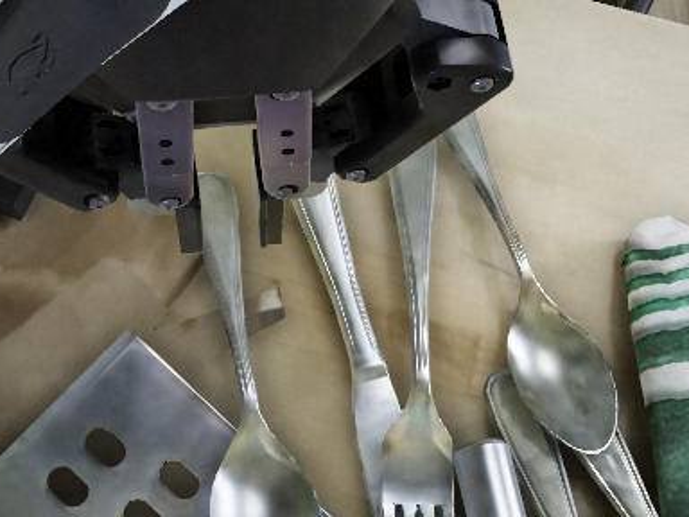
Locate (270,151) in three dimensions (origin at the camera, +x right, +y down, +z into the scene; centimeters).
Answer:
(-1.7, -2.5, 24.9)

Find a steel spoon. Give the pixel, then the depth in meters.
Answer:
[555,381], 0.383 meters

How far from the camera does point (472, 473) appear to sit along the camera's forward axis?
14.00 inches

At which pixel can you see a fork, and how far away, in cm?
(417, 478), 36.5 cm

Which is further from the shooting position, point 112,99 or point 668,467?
point 668,467

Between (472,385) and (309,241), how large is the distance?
80mm

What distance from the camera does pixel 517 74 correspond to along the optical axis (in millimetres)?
439

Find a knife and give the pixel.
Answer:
[374,406]

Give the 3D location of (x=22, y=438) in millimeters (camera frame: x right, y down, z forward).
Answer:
(-104, 58, 347)

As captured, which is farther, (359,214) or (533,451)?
(359,214)

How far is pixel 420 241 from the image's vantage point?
1.289ft

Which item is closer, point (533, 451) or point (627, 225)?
point (533, 451)

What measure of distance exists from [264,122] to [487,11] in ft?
0.186

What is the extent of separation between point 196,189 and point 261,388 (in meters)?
0.115

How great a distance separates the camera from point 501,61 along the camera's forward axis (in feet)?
0.782

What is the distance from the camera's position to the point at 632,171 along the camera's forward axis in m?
0.425

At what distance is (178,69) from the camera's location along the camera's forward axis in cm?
17.9

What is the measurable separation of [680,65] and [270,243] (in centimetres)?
22.1

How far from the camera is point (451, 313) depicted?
0.396 meters

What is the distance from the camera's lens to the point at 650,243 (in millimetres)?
397
